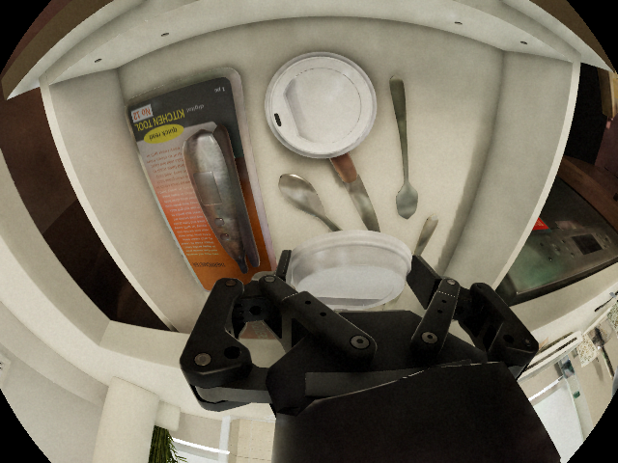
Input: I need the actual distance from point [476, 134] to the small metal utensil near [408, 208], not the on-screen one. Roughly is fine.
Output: approximately 11 centimeters
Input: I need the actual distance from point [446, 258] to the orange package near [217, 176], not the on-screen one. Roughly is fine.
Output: approximately 31 centimeters
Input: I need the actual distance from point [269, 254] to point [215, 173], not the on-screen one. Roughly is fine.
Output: approximately 12 centimeters
